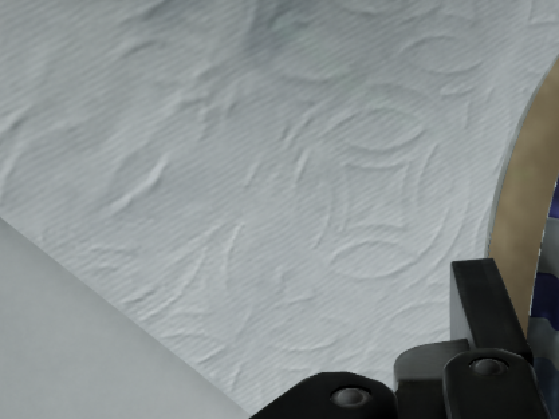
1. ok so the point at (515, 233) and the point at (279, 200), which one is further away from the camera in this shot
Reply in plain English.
Of the point at (515, 233) and the point at (279, 200), the one with the larger depth is the point at (279, 200).
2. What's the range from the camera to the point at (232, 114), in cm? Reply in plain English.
In this image, the depth of the point at (232, 114) is roughly 24.1 centimetres.
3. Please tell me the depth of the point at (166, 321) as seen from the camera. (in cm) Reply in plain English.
By my estimate, the point at (166, 321) is 24.7 centimetres from the camera.
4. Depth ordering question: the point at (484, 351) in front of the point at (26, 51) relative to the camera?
Yes.
